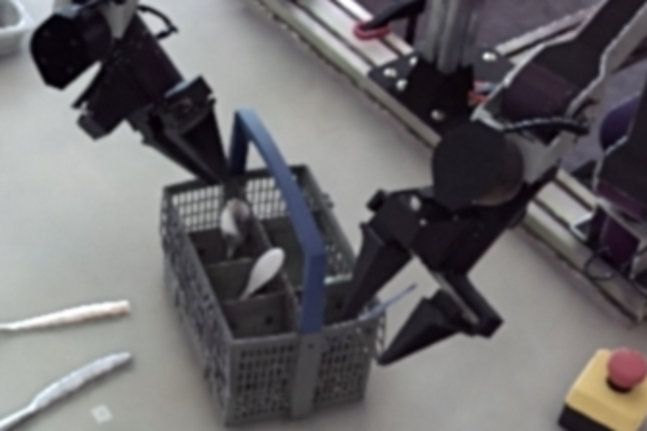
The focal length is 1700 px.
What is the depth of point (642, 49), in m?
2.056
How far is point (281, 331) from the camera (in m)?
1.577
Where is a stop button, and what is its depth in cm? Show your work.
Location: (618, 397)
Opposite edges: (579, 378), (644, 417)
Apparent size = √((644 - 579)² + (417 - 378)²) = 76 px
True size ≈ 6.9 cm
Depth = focal length × true size / apparent size = 1700 × 6.9 / 76 = 154.3 cm
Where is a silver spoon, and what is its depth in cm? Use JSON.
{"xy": [236, 227], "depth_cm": 161.1}
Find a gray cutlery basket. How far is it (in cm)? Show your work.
Location: (205, 285)
Opposite edges: (176, 307), (345, 234)
Apparent size = √((345 - 176)² + (307 - 234)²) = 184 px
True size ≈ 18.3 cm
Depth = focal length × true size / apparent size = 1700 × 18.3 / 184 = 169.1 cm
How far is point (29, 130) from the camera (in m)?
1.858
